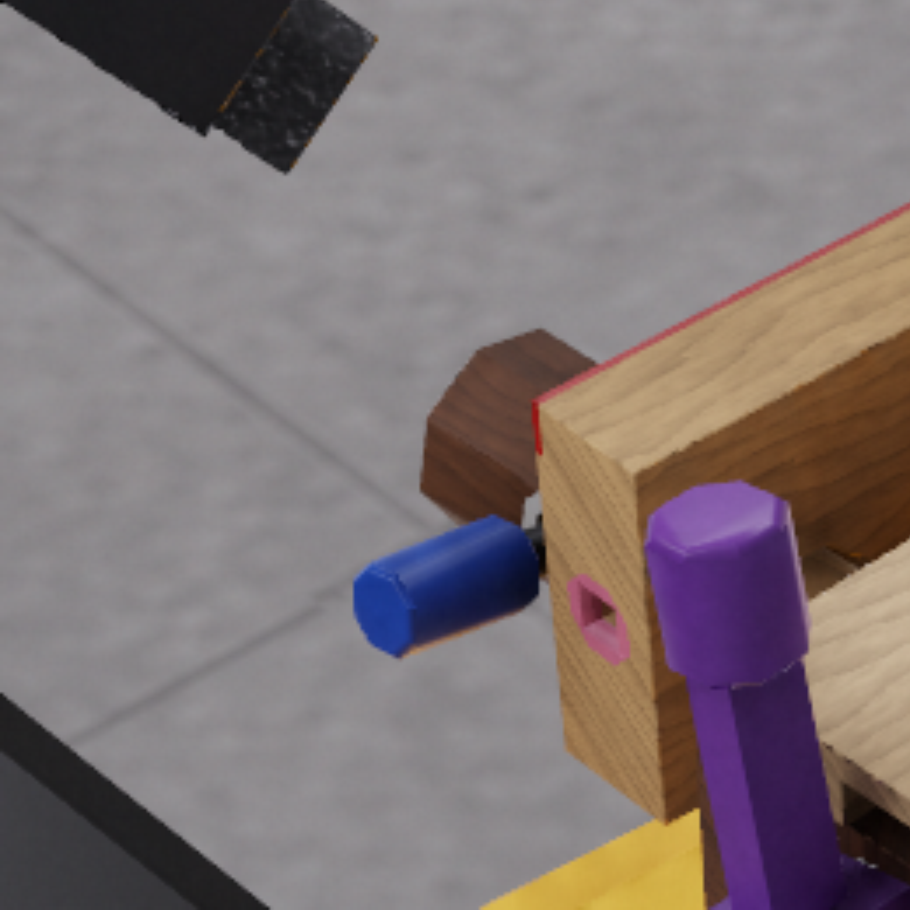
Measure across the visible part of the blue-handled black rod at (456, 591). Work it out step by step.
Physical size ~ 1.6 cm
Edges: (434, 535), (472, 632)
Apparent size = sqrt((472 - 434)**2 + (632 - 535)**2) = 104 px
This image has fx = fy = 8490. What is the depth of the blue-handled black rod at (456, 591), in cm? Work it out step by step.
Distance = focal length * physical size / apparent size = 8490 * 1.6 / 104 = 130.6 cm
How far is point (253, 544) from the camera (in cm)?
293.0
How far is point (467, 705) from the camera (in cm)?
285.9
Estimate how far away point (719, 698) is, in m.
1.199
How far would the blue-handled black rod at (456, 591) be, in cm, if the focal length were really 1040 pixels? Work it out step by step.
Distance = focal length * physical size / apparent size = 1040 * 1.6 / 104 = 16.0 cm
